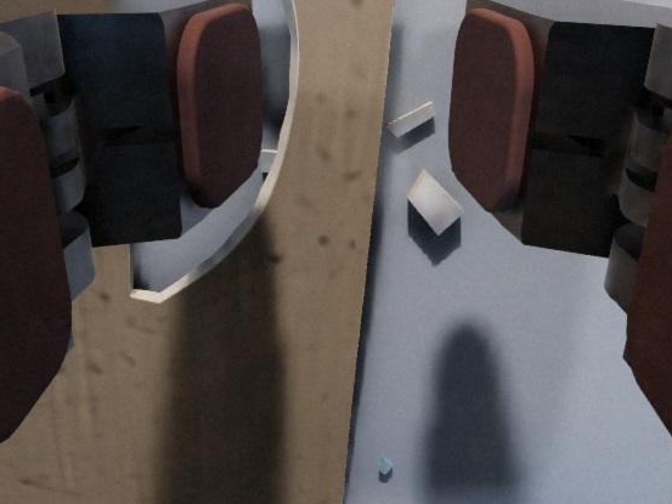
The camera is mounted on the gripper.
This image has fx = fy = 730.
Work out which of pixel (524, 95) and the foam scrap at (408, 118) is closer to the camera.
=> That would be pixel (524, 95).
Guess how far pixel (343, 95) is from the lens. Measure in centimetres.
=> The camera is 16.7 centimetres from pixel (343, 95).
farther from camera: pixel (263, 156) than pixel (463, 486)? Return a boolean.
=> false
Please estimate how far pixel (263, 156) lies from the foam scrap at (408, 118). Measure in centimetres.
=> Approximately 3.9 centimetres.
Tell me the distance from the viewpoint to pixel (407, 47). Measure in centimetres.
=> It's about 18.8 centimetres away.
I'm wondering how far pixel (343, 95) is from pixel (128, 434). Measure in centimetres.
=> approx 10.9 centimetres
